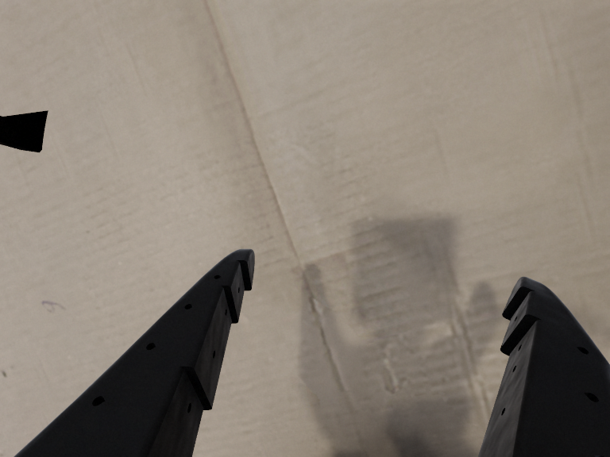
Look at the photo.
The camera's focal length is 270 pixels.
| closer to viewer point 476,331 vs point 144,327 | Point 476,331 |
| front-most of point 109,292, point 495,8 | Point 495,8 |
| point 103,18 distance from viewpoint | 13.3 cm |
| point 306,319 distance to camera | 13.8 cm |
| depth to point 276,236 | 13.4 cm |
